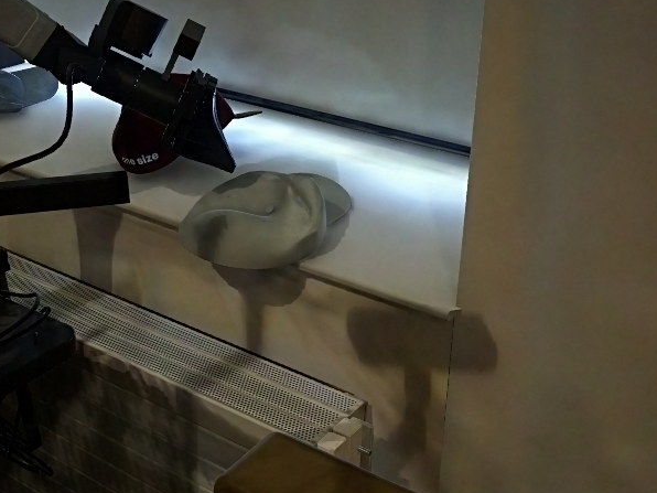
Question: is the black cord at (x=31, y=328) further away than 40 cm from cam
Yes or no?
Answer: yes

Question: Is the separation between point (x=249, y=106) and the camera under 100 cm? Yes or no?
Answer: no

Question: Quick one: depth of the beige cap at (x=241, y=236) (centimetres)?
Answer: 113

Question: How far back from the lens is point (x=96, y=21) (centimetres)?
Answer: 179

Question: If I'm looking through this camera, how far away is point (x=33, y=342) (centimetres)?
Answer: 104

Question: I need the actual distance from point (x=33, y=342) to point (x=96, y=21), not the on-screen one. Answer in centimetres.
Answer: 93

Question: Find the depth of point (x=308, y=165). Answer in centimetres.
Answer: 145

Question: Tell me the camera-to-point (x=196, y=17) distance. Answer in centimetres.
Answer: 164

